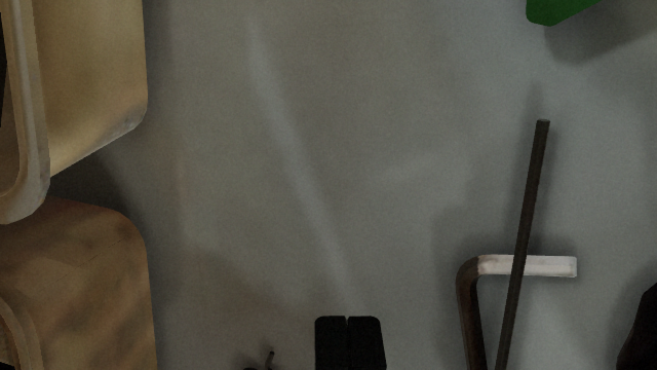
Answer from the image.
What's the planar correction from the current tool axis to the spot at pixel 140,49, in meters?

left: 0.083 m, then up: 0.033 m

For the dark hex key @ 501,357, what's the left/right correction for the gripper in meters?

right: 0.070 m

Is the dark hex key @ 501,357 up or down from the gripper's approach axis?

down

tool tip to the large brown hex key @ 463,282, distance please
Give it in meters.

0.118 m

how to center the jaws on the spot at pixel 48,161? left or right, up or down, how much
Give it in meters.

left: 0.101 m, then up: 0.014 m

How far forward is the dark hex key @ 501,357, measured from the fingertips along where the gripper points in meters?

0.077 m

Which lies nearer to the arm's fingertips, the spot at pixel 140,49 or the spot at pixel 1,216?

the spot at pixel 1,216

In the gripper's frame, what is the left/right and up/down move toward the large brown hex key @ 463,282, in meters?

right: 0.055 m, then down: 0.050 m

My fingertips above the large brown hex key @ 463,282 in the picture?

no

